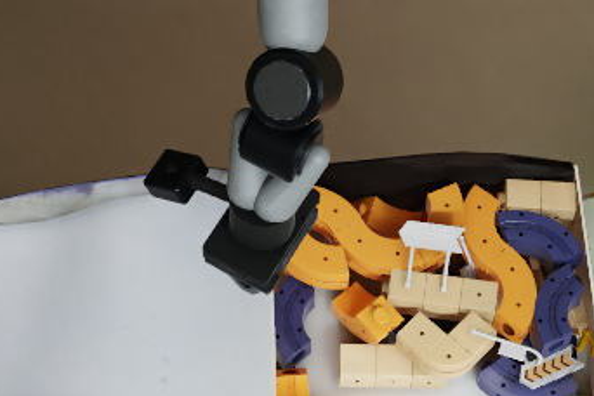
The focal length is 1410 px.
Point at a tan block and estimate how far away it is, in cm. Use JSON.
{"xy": [554, 205], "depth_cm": 142.7}
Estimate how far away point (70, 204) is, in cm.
143.8
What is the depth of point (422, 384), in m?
1.395
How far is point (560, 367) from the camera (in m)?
1.378
